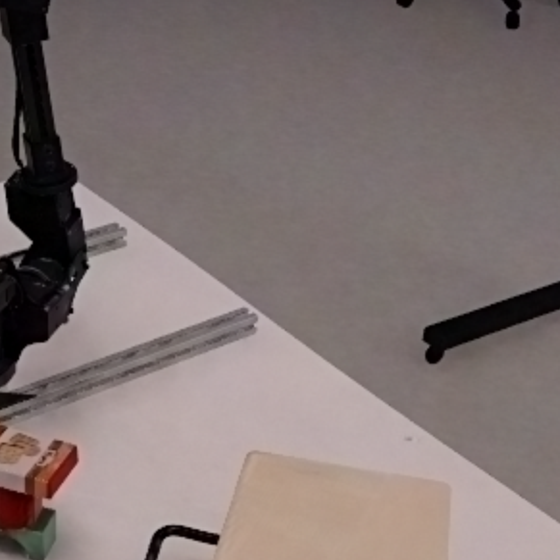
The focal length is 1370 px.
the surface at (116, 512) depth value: 105.5 centimeters
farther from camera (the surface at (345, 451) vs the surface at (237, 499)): the surface at (345, 451)
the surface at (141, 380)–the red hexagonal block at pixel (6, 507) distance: 27.7 centimeters
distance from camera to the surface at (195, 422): 117.3 centimeters
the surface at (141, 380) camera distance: 122.3 centimeters
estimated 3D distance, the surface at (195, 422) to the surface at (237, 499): 26.1 centimeters
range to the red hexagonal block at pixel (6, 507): 96.5 centimeters
